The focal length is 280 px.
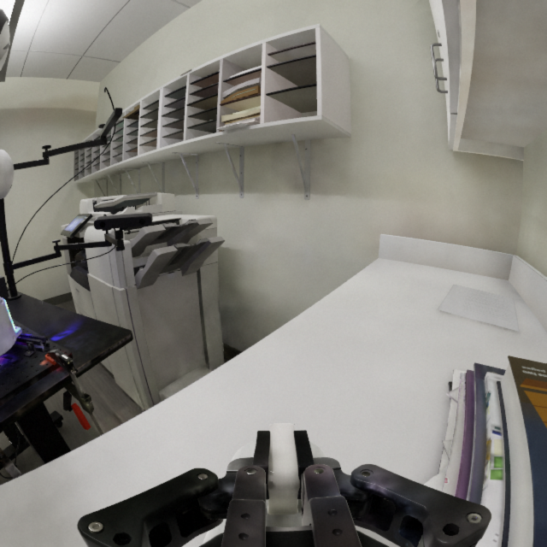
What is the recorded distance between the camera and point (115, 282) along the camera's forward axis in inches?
39.58

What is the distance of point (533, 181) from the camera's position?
1.948 ft

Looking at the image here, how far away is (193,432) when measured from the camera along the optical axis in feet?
0.840

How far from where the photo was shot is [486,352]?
1.247 feet

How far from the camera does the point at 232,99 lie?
1026 mm

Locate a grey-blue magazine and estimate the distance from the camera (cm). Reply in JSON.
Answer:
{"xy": [473, 494], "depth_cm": 12.7}

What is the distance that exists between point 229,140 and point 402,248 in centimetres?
94.5

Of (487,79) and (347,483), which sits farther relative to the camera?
(487,79)

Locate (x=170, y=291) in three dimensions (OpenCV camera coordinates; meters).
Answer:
(-0.485, 0.087, 1.236)

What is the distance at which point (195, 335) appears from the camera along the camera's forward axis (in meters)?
1.416

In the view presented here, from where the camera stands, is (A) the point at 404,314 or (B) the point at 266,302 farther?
(B) the point at 266,302

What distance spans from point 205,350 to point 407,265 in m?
1.129

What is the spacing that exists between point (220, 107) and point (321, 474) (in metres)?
1.312

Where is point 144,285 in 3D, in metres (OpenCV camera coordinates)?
(-0.546, 0.049, 1.075)

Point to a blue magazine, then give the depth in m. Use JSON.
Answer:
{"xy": [477, 367], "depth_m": 0.289}

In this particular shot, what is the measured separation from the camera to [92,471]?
0.587 ft

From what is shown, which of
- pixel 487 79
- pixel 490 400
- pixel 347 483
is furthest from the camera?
pixel 487 79

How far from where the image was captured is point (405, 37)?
2.603ft

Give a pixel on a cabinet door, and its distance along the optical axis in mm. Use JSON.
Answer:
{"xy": [449, 26], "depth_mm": 189}

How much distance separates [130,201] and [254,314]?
1.030 meters

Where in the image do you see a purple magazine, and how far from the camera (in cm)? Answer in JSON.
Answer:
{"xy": [464, 460], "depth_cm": 16.7}

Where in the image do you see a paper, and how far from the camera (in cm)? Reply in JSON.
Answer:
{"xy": [462, 307], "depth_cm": 58.0}
